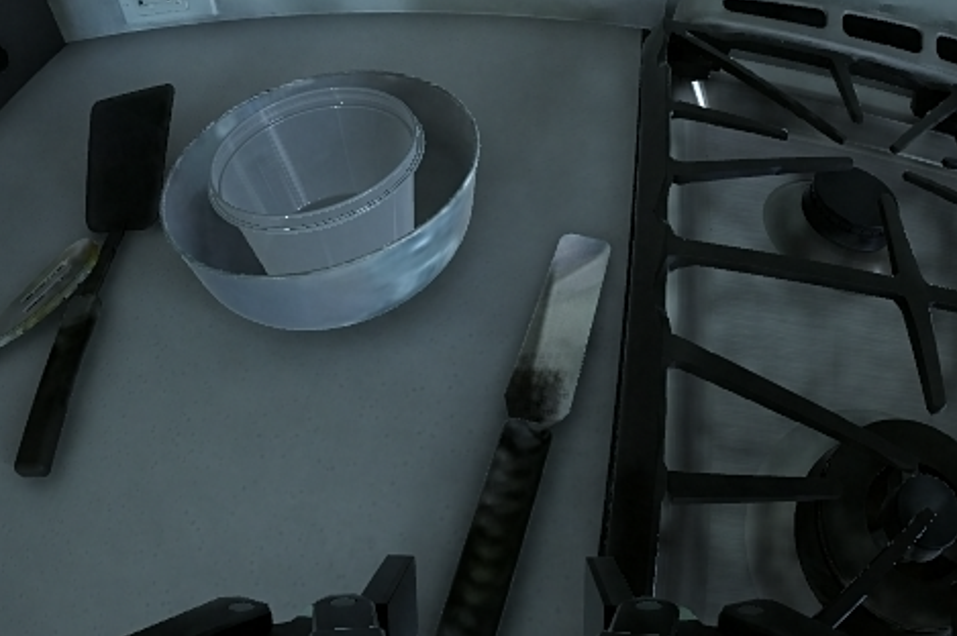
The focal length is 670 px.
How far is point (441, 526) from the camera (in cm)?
29.2
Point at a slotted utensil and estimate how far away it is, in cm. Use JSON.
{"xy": [35, 304], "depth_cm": 35.2}
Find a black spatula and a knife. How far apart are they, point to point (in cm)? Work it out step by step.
Black spatula: pixel (113, 208), depth ≈ 39.7 cm
Knife: pixel (500, 528), depth ≈ 27.4 cm
Offset in the image plane ≈ 33.4 cm
Depth offset = 39.7 − 27.4 = 12.3 cm
Total distance = √(offset in the image plane² + depth offset²) = √(33.4² + 12.3²) = 35.6 cm
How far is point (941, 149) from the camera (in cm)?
46.9
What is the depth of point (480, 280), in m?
0.369
